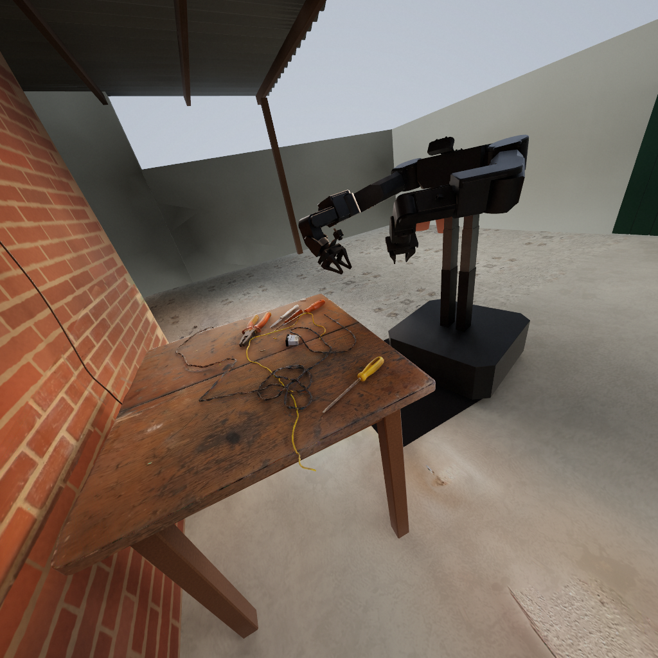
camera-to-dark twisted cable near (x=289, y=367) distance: 27 inches
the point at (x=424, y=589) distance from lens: 31 inches
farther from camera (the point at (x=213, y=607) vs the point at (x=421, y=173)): the point at (x=421, y=173)
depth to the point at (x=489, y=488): 39 inches
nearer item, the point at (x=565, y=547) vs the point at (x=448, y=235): the point at (x=565, y=547)
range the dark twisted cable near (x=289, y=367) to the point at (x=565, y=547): 41 inches
